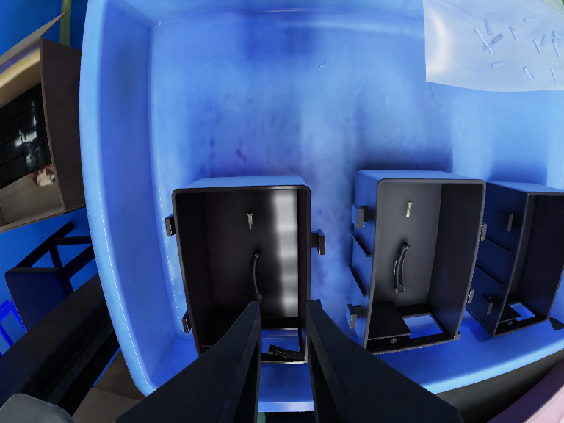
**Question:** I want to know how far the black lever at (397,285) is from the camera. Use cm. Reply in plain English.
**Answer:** From where the picture was taken, the black lever at (397,285) is about 22.3 cm away.

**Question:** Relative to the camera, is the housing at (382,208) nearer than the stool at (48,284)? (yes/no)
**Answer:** yes

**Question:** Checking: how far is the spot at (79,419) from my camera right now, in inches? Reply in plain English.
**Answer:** The spot at (79,419) has a depth from the camera of 21.8 in.

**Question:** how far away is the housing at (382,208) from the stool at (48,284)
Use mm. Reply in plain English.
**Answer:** Between the stool at (48,284) and the housing at (382,208), the distance is 828 mm.

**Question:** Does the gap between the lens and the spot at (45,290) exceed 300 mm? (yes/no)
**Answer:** yes

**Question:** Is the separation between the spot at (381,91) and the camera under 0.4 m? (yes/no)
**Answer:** yes

